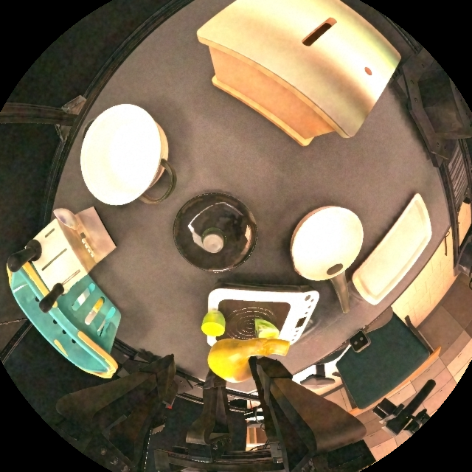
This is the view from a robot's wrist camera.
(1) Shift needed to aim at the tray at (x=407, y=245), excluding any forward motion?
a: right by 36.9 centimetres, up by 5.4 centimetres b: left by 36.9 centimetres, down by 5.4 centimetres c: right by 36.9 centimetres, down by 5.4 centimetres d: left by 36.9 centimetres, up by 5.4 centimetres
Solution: a
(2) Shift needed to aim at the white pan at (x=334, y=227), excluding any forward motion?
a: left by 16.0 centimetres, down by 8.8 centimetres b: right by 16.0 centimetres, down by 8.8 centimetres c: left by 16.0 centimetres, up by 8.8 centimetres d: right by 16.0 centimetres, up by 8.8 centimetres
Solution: d
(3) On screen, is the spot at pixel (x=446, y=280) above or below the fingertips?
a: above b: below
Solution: a
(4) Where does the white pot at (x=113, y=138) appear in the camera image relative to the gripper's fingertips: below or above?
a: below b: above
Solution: b
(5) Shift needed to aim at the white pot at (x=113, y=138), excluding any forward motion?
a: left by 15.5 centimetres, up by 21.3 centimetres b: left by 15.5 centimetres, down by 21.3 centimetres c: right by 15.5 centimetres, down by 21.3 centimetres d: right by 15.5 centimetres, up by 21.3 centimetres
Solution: a
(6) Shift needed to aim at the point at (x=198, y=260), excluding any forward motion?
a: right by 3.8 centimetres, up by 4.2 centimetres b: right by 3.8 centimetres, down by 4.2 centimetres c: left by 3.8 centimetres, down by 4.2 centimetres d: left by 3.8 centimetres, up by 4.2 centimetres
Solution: d
